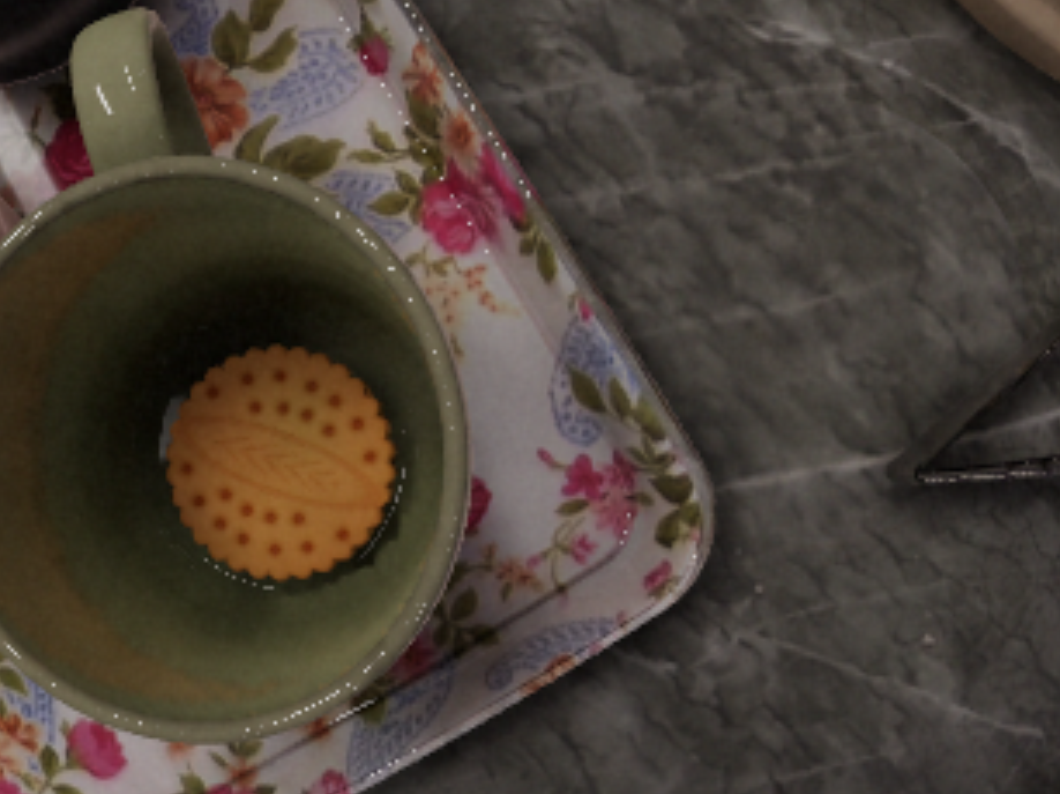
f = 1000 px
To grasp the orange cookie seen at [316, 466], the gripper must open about 49mm.
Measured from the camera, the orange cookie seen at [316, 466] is 206mm away.
